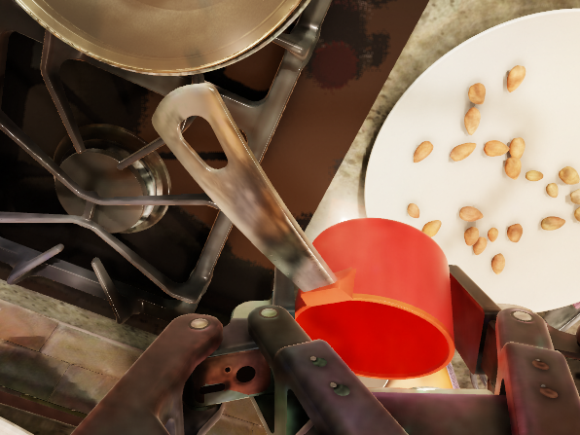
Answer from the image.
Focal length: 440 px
distance between the red measuring cup at pixel (376, 323) and the grate at pixel (259, 130): 20.1 centimetres.
closer to camera (pixel (461, 283) vs the grate at pixel (259, 130)): Pixel (461, 283).
estimated 3D distance, pixel (346, 85) to pixel (31, 90): 25.7 centimetres.
depth order pixel (367, 369) vs pixel (541, 398) - farther: Pixel (367, 369).
pixel (27, 220) depth value: 35.2 centimetres.
point-to-point distance pixel (11, 247)–pixel (461, 283): 41.3 centimetres.
Distance (pixel (541, 398), pixel (367, 369)): 8.6 centimetres.
